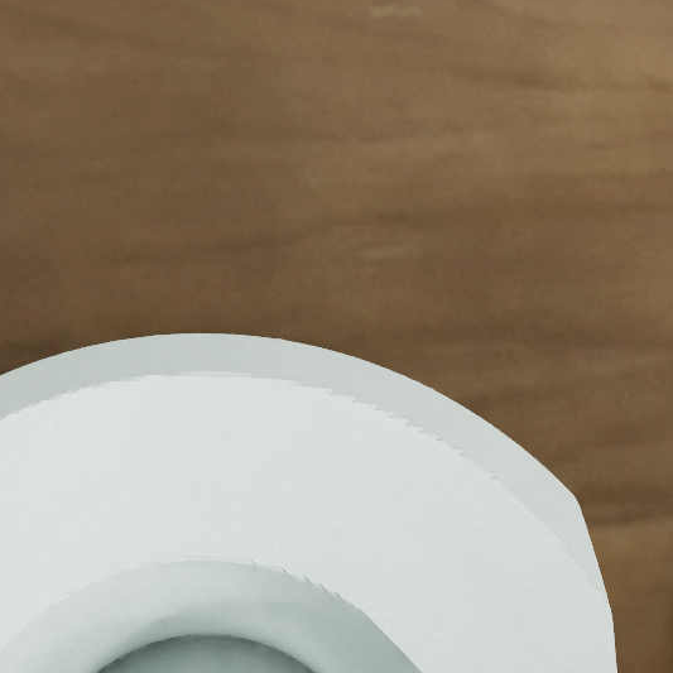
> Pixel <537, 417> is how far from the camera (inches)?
approximately 10.8 inches
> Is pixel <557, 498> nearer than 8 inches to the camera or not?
yes
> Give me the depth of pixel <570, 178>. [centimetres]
approximately 30.7 centimetres
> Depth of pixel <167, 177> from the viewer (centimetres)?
approximately 27.2 centimetres
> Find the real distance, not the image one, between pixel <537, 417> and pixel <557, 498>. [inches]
approximately 6.5 inches
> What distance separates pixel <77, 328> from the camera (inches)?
approximately 9.8 inches
